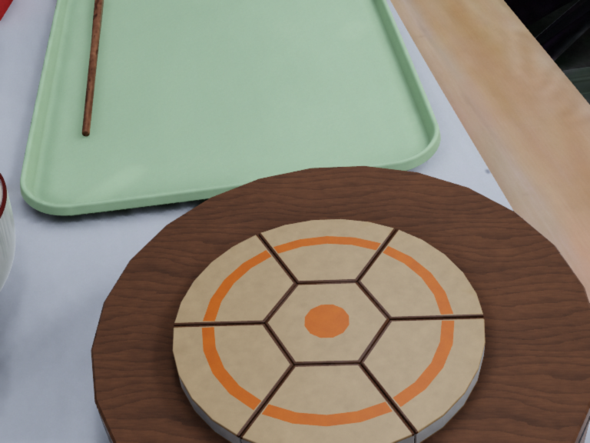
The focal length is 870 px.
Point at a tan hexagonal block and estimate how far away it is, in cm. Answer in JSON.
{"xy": [339, 326], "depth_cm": 34.8}
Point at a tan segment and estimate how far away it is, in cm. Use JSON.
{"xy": [341, 248], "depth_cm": 38.2}
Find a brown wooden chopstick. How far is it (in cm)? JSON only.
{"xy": [97, 31], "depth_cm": 68.2}
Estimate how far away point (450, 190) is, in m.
0.420
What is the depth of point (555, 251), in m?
0.384
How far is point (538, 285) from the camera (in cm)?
36.9
